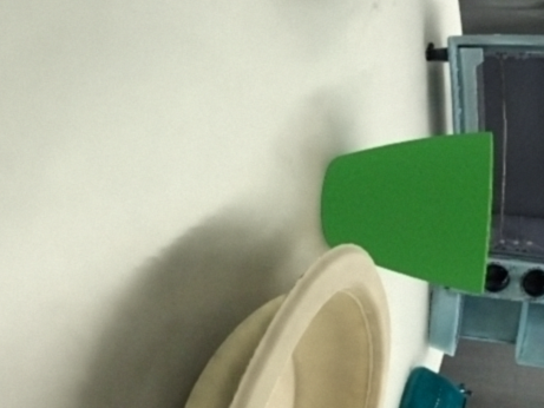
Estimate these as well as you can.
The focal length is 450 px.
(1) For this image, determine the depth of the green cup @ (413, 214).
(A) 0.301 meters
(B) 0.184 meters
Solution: (B) 0.184 meters
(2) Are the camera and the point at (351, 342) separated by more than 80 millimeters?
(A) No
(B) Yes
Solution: (B) Yes
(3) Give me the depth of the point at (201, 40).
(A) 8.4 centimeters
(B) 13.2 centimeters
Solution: (B) 13.2 centimeters
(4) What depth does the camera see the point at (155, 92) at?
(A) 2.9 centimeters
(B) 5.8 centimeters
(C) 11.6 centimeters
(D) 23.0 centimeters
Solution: (C) 11.6 centimeters
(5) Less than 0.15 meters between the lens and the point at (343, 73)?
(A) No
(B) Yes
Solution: (A) No
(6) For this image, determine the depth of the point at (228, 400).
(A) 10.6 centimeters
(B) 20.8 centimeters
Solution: (A) 10.6 centimeters
